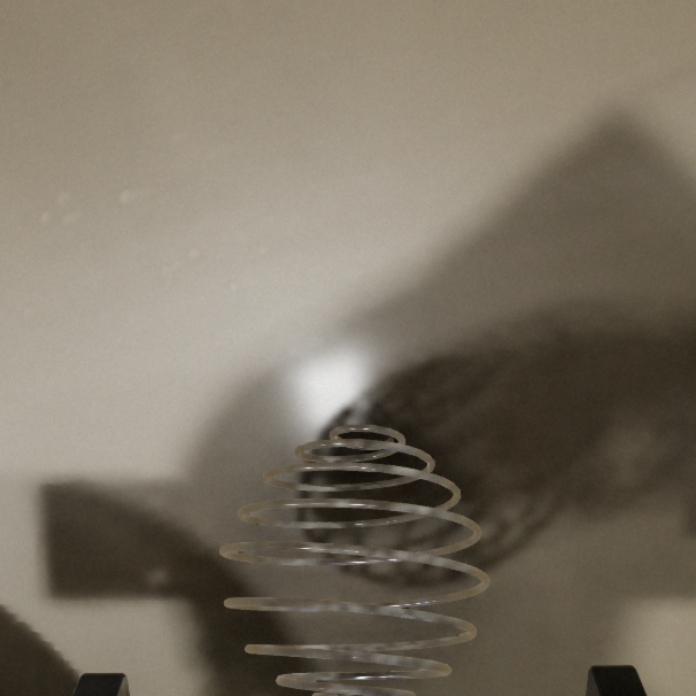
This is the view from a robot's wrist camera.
In this picture, how far from the camera is the spot at (177, 183)? Measure in metres.
Answer: 0.169
In the actual world, the wire ball at pixel (334, 651) is how far from the spot at (509, 579)? Measure in metres.
Answer: 0.067
Of the wire ball at pixel (334, 651) and the spot at (509, 579), which one is farther from the camera?
Answer: spot at (509, 579)
How far does the spot at (400, 651) lie from the point of view of this shot? Measure in metres.
Answer: 0.185
What is the depth value of the spot at (482, 306)? Measure in metres.
Answer: 0.172
